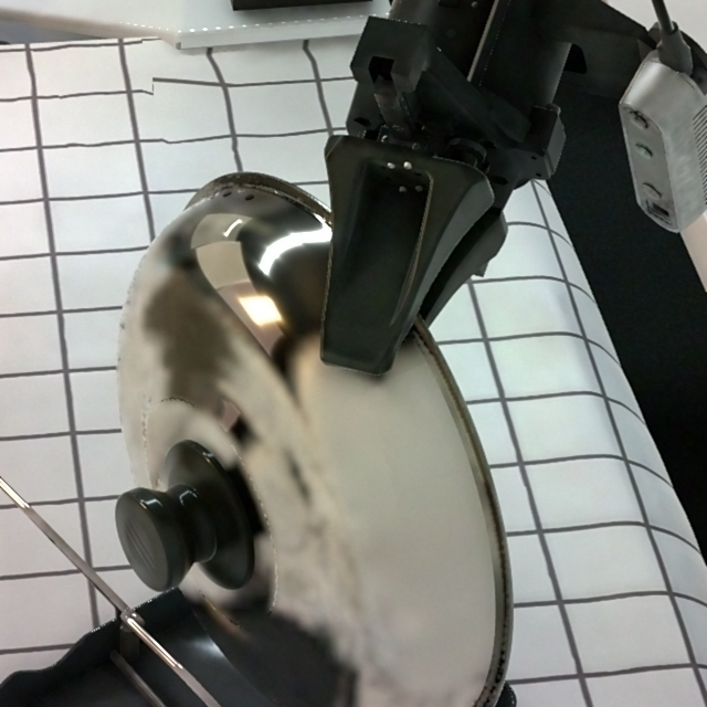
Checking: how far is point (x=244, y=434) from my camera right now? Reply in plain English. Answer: Point (x=244, y=434) has a depth from the camera of 2.9 ft.
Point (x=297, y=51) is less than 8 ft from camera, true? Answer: yes
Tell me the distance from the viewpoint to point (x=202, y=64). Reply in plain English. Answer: Measured from the camera, point (x=202, y=64) is 4.5 ft away.
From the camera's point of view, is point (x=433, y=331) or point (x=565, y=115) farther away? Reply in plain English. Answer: Of point (x=565, y=115) and point (x=433, y=331), the one with the larger depth is point (x=565, y=115).
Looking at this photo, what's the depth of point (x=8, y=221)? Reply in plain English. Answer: In camera coordinates, point (x=8, y=221) has a depth of 4.2 ft.
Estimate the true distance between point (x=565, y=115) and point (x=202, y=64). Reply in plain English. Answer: A string stretched from point (x=565, y=115) to point (x=202, y=64) would measure 4.0 ft.
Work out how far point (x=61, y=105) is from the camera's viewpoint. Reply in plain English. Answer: The camera sees point (x=61, y=105) at a depth of 4.4 ft.
